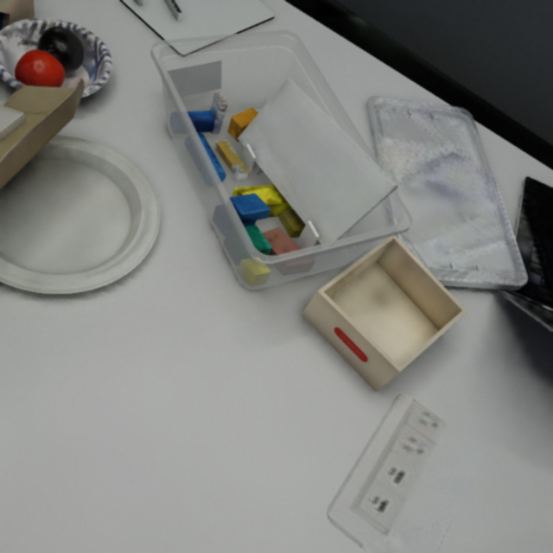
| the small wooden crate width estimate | 15.0 centimeters. |
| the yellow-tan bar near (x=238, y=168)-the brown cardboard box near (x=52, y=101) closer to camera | The brown cardboard box. |
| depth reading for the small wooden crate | 80.9 centimeters. |
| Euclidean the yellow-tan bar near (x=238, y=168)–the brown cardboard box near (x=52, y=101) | 24.1 centimeters. |
